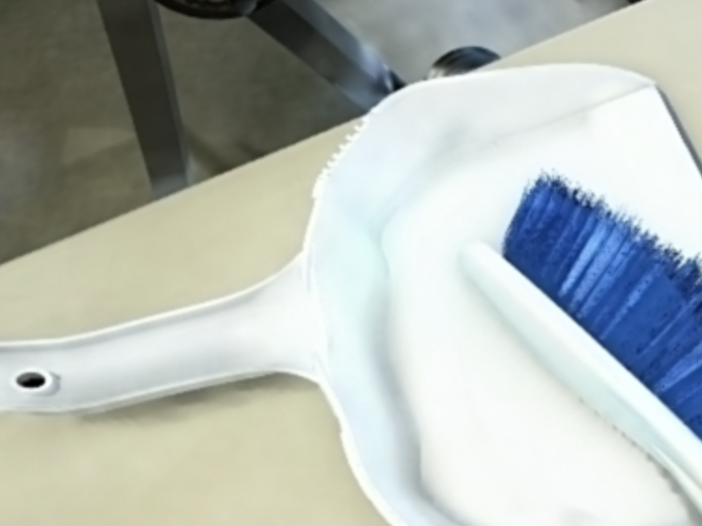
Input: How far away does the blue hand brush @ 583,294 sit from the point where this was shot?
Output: 28.7 centimetres.
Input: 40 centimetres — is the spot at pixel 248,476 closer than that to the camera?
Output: Yes.
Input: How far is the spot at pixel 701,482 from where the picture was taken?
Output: 23.3 centimetres.
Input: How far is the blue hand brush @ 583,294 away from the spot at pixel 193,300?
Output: 19.7 centimetres.
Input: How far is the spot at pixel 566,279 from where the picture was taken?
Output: 29.0 centimetres.
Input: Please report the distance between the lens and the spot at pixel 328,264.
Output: 31.8 centimetres.
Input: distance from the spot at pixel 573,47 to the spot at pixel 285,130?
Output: 123.5 centimetres.
